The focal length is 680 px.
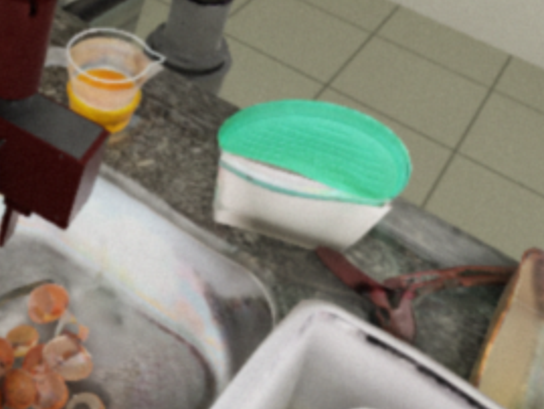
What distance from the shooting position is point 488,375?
71.9 centimetres

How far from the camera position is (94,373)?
0.75 m

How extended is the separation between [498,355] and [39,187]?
472 mm

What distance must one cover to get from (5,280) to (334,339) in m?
0.42

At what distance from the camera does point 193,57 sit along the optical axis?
1171mm

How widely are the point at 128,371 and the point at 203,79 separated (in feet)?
1.91

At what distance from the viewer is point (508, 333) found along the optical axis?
2.477ft

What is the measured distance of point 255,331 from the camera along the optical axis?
749mm

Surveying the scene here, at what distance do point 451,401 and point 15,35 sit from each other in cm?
40.7

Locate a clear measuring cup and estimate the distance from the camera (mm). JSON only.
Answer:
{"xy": [94, 55], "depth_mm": 788}

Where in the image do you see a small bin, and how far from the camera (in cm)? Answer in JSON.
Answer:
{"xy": [338, 187], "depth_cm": 67.8}

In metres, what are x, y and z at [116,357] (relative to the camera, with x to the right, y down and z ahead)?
(-0.180, 0.176, 0.772)

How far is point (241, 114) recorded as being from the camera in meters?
0.62

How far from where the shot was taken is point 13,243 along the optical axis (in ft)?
2.69

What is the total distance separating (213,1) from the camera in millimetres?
1102

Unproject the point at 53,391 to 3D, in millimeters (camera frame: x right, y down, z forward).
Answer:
(-236, 204, 714)
